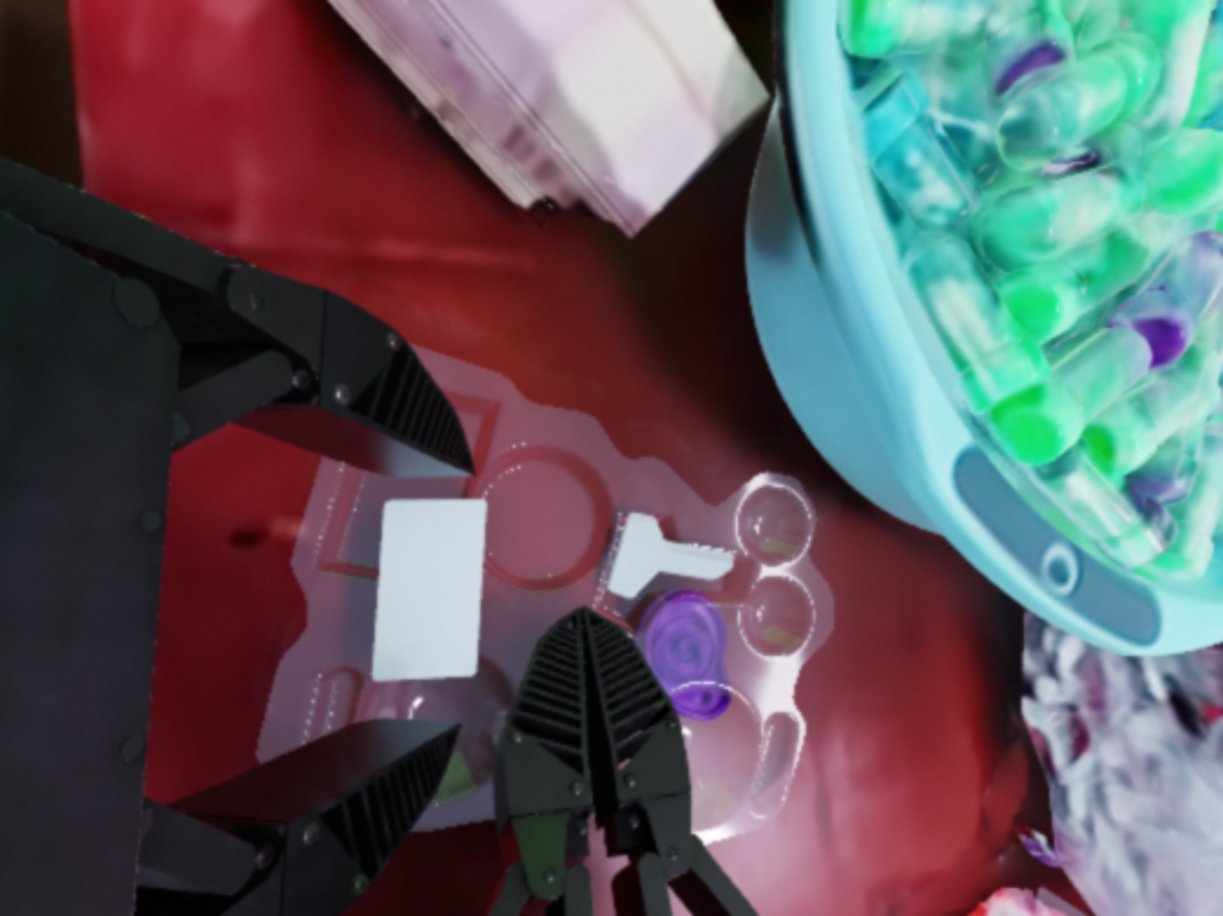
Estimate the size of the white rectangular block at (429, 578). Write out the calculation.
True size ≈ 5.4 cm
Edges: (423, 679), (434, 499)
Apparent size = √((434 - 423)² + (679 - 499)²) = 180 px
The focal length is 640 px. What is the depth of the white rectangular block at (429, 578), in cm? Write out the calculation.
Depth = focal length · true size / apparent size = 640 · 5.4 / 180 = 19.2 cm
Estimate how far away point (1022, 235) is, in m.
0.168
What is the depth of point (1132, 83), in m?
0.169
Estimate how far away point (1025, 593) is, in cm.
17.4
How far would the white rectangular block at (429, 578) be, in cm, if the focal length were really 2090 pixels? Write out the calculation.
Depth = focal length · true size / apparent size = 2090 · 5.4 / 180 = 62.7 cm
